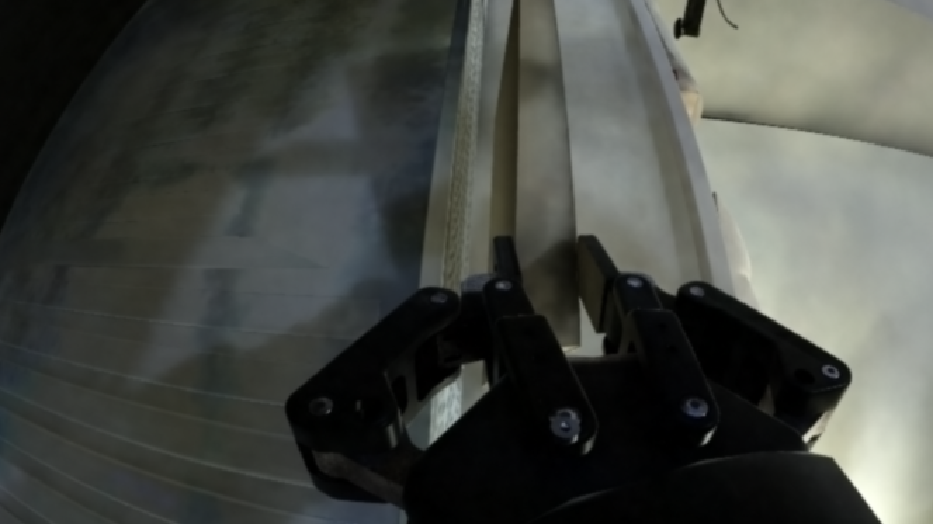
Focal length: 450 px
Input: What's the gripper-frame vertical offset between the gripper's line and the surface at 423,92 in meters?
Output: up 0.055 metres
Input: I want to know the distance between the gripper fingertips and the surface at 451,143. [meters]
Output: about 0.100 metres
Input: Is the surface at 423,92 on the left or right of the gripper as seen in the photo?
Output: left
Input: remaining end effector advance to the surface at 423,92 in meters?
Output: about 0.124 metres
